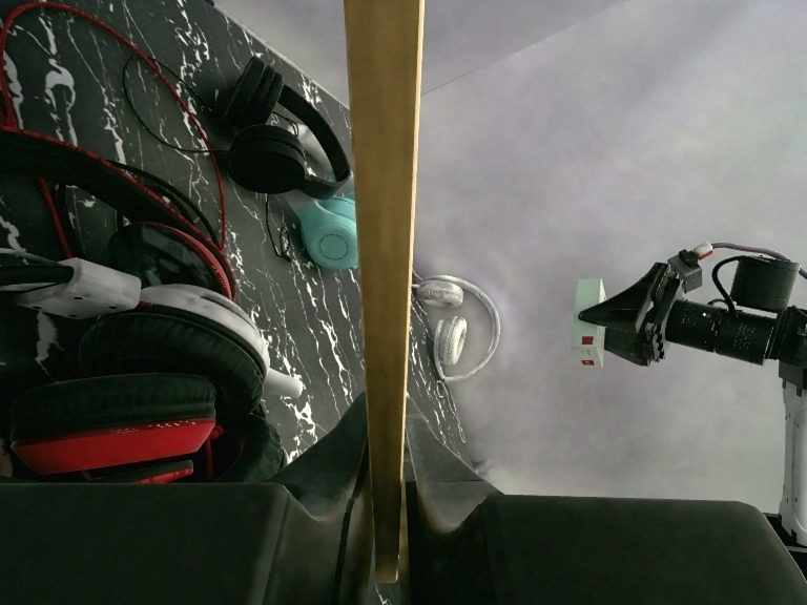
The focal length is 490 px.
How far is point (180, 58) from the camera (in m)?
0.460
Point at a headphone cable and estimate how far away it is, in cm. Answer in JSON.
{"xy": [173, 190], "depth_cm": 38.3}
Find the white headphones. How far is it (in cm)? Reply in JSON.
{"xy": [451, 350], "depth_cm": 86.5}
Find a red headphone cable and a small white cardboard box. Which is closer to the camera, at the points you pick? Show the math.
Red headphone cable: at (19, 9), depth ≈ 31.2 cm
Small white cardboard box: at (586, 292), depth ≈ 67.8 cm
Compare the depths: 31.2 < 67.8
Closer to the camera: red headphone cable
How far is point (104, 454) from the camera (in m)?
0.209
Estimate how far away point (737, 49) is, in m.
0.777
